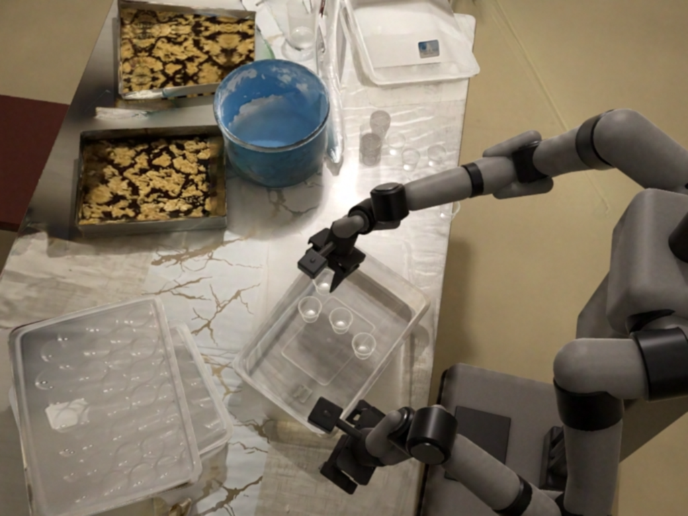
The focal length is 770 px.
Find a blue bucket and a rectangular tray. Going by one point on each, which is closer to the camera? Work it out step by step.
Blue bucket: pixel (269, 148), depth: about 160.1 cm
Rectangular tray: pixel (196, 39), depth: about 193.5 cm
Comparison: 160.1 < 193.5
Closer: blue bucket
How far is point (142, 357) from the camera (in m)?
1.408
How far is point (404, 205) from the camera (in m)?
1.372
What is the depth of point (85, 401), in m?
1.364
